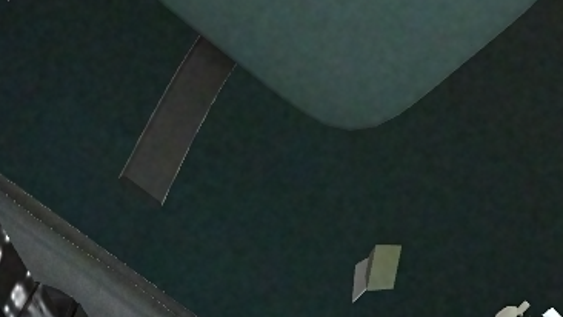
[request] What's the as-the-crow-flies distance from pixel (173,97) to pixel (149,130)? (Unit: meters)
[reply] 0.08 m
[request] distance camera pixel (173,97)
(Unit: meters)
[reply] 2.01 m
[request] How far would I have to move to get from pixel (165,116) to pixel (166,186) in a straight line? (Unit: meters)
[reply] 0.13 m
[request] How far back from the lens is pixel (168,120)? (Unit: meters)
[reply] 1.98 m
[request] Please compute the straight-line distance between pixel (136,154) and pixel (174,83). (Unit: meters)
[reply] 0.16 m
